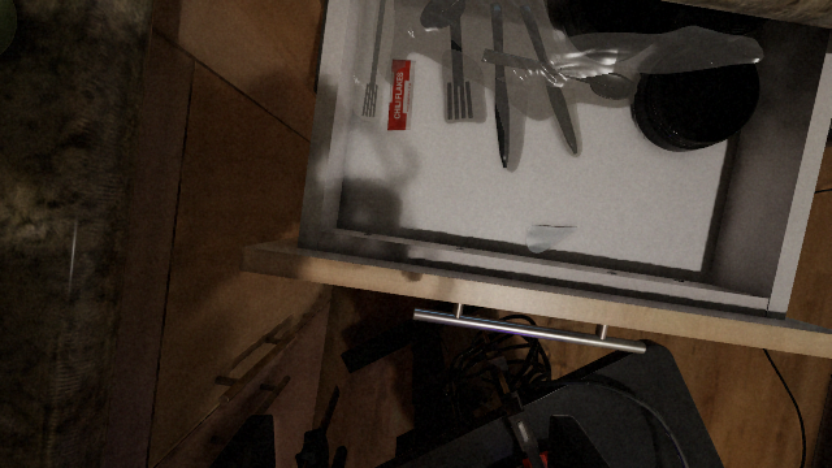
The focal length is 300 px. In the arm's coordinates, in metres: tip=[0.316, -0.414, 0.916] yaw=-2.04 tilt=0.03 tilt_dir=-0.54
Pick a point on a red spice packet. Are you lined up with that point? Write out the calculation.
Red spice packet: at (397, 105)
Where the gripper would land: (414, 239)
Offset right in the picture ≈ -0.018 m
Offset up in the picture ≈ 0.178 m
Picture right, in the arm's axes = (cos(yaw), sin(yaw)) = (cos(-2.04), sin(-2.04)) = (-0.452, -0.892)
Picture up, in the arm's axes = (-sin(yaw), cos(yaw)) = (0.892, -0.452)
Move = offset right × picture right + offset up × picture up = -0.018 × (-0.452, -0.892) + 0.178 × (0.892, -0.452) = (0.167, -0.064) m
Target = tip + move = (0.316, -0.414) + (0.167, -0.064) = (0.483, -0.478) m
Distance to move = √(0.167² + (-0.064)²) = 0.179 m
Lined up (within 0.02 m)? 0.179 ≥ 0.02, so no
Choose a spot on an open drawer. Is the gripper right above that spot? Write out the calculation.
Open drawer: at (663, 241)
Where the gripper would land: (414, 239)
Offset right in the picture ≈ 0.249 m
Offset up in the picture ≈ 0.049 m
Picture right, in the arm's axes = (cos(yaw), sin(yaw)) = (cos(-2.04), sin(-2.04)) = (-0.452, -0.892)
Picture up, in the arm's axes = (-sin(yaw), cos(yaw)) = (0.892, -0.452)
Move = offset right × picture right + offset up × picture up = 0.249 × (-0.452, -0.892) + 0.049 × (0.892, -0.452) = (-0.069, -0.244) m
Target = tip + move = (0.316, -0.414) + (-0.069, -0.244) = (0.247, -0.658) m
Distance to move = √((-0.069)² + (-0.244)²) = 0.254 m
Lined up (within 0.02 m)? 0.254 ≥ 0.02, so no
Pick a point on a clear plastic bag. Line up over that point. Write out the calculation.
Clear plastic bag: at (586, 63)
Where the gripper would land: (414, 239)
Offset right in the picture ≈ 0.151 m
Offset up in the picture ≈ 0.208 m
Picture right, in the arm's axes = (cos(yaw), sin(yaw)) = (cos(-2.04), sin(-2.04)) = (-0.452, -0.892)
Picture up, in the arm's axes = (-sin(yaw), cos(yaw)) = (0.892, -0.452)
Move = offset right × picture right + offset up × picture up = 0.151 × (-0.452, -0.892) + 0.208 × (0.892, -0.452) = (0.117, -0.229) m
Target = tip + move = (0.316, -0.414) + (0.117, -0.229) = (0.433, -0.643) m
Distance to move = √(0.117² + (-0.229)²) = 0.257 m
Lined up already (within 0.02 m)? 0.257 ≥ 0.02, so no
